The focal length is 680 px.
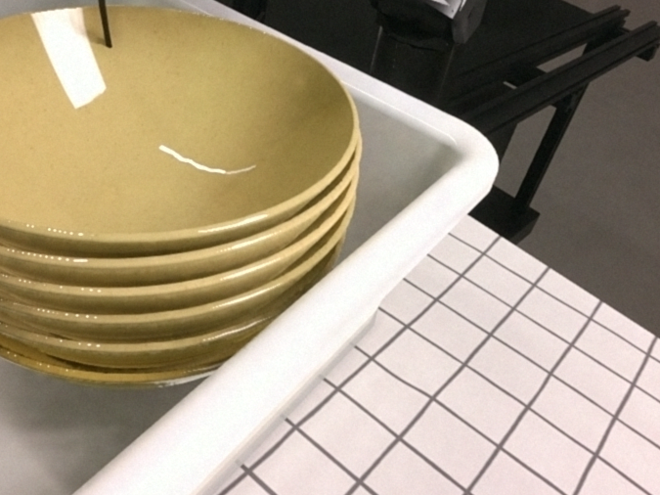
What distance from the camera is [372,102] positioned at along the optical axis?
410mm

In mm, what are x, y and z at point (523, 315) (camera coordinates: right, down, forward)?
(145, 50, 512)

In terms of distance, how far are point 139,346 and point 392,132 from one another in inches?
8.11

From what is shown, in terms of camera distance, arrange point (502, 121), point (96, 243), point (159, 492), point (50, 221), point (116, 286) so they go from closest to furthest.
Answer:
1. point (159, 492)
2. point (96, 243)
3. point (116, 286)
4. point (50, 221)
5. point (502, 121)

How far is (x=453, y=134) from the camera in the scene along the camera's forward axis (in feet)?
1.29

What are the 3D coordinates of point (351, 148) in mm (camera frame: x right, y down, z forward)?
(10, -46, 313)

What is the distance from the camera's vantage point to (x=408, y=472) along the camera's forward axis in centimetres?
39.2

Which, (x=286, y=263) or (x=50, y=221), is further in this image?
(x=50, y=221)

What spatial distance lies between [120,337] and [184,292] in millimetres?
42

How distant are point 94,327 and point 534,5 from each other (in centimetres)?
113.4

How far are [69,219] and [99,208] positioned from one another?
1.8 centimetres

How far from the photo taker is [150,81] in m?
0.41

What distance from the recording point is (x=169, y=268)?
0.847ft

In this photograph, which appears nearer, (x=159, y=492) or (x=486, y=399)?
(x=159, y=492)

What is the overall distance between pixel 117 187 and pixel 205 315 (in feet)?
0.45

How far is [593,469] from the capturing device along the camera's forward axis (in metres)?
0.42

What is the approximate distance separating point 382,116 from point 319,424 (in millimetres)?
186

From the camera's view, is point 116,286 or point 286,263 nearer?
point 116,286

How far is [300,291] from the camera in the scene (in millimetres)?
320

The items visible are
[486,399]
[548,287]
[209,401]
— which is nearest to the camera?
[209,401]

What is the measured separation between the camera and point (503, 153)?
55.71 inches

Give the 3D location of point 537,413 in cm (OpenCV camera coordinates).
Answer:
(13.3, 10.6, 44.4)

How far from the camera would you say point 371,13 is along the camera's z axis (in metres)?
1.02
